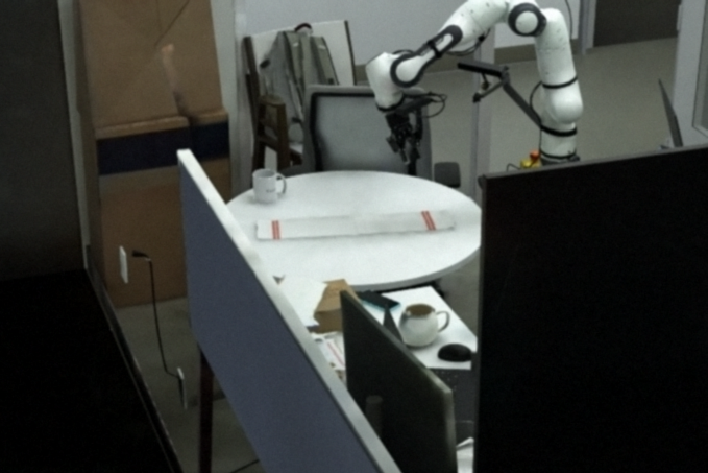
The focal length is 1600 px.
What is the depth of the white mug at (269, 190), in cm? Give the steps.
Actual size: about 12.3 cm
Edge pixels: (269, 169), (269, 203)
Apparent size = 203 - 169 = 34 px
Distance from the camera = focal length * actual size / apparent size = 1600 * 12.3 / 34 = 578.8 cm
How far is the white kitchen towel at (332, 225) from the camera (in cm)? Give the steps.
Actual size: about 65.5 cm
Edge pixels: (256, 230), (452, 219)
Apparent size = sqrt((452 - 256)^2 + (230 - 219)^2) = 196 px
Distance from the camera = focal length * actual size / apparent size = 1600 * 65.5 / 196 = 534.7 cm
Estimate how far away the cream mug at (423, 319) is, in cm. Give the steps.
Actual size: about 12.6 cm
Edge pixels: (417, 345), (428, 304)
Apparent size = sqrt((428 - 417)^2 + (345 - 304)^2) = 42 px
Distance from the camera = focal length * actual size / apparent size = 1600 * 12.6 / 42 = 480.0 cm
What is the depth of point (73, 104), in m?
6.416
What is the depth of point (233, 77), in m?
6.560
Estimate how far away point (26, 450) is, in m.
5.543
